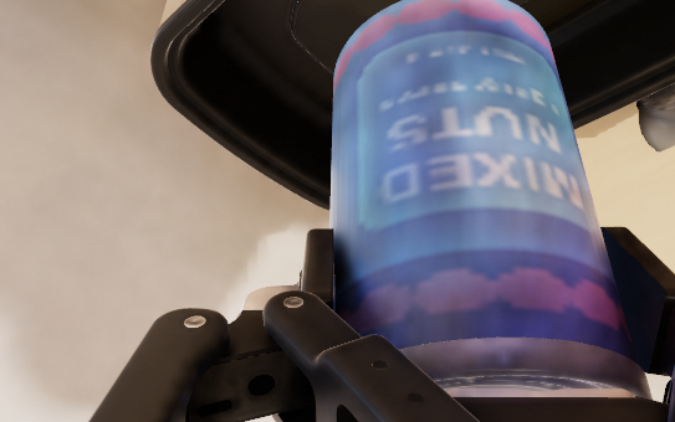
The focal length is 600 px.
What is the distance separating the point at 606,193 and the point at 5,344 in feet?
1.13

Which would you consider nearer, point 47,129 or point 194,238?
point 47,129

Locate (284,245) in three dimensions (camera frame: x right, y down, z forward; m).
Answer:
(-0.041, 0.026, 0.463)

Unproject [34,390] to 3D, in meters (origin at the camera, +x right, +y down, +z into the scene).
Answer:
(-0.138, 0.082, 0.275)

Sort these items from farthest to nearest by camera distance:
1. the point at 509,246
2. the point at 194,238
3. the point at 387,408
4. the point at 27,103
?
the point at 194,238, the point at 27,103, the point at 509,246, the point at 387,408

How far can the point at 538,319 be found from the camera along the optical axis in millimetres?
116

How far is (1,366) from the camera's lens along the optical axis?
268 millimetres

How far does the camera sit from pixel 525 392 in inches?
3.77

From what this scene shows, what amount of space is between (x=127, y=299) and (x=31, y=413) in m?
0.08

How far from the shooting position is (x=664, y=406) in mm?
91

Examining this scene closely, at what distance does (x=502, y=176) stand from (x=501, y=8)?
6.3 centimetres

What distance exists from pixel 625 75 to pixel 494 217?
16.2 centimetres

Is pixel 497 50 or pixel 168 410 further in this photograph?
pixel 497 50

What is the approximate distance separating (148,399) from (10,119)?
0.27 m

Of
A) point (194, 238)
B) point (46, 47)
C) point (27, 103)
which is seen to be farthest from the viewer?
point (194, 238)

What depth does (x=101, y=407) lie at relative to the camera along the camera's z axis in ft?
0.29

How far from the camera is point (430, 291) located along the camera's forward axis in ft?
0.40

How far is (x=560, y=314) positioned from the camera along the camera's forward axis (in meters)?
0.12

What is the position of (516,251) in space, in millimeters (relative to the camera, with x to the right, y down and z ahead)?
(37, 8, 124)

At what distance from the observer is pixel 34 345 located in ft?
0.93

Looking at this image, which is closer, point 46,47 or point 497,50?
point 497,50

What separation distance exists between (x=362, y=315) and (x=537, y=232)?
0.04 metres

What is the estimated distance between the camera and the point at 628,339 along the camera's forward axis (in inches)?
5.05
